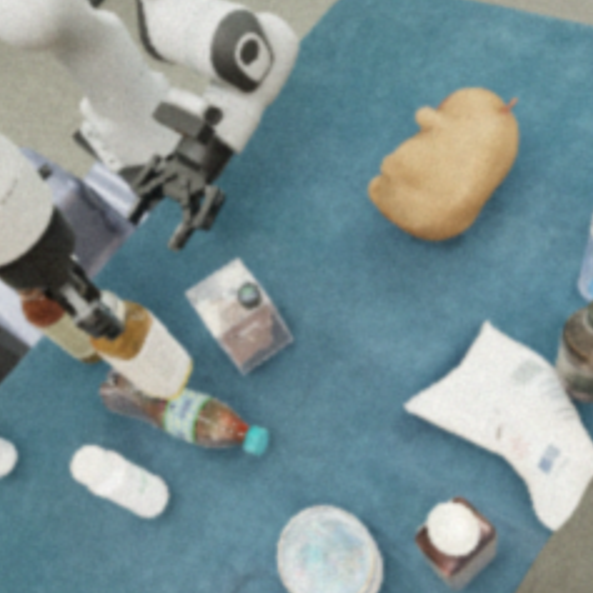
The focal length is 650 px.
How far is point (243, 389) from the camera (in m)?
0.85
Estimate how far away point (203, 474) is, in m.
0.81
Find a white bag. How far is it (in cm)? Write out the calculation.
Location: (549, 434)
Edge pixels: (494, 452), (557, 375)
Span in the image = √((557 - 494)² + (452 - 375)²) = 99 px
Physical span ≈ 10.6 cm
Distance from the camera = focal length × physical span / span in the image = 650 × 10.6 / 99 = 69.6 cm
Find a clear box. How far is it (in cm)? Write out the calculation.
Location: (228, 321)
Edge pixels: (212, 334), (267, 297)
Span in the image = √((267 - 212)² + (334 - 297)²) = 66 px
Physical span ≈ 7.9 cm
Distance from the camera = focal length × physical span / span in the image = 650 × 7.9 / 66 = 77.8 cm
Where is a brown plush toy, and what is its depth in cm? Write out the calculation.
Location: (434, 186)
Edge pixels: (402, 229), (495, 94)
Span in the image = √((495 - 402)² + (229 - 94)²) = 164 px
Physical span ≈ 20.0 cm
Distance from the camera = focal length × physical span / span in the image = 650 × 20.0 / 164 = 79.3 cm
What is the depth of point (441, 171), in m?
0.76
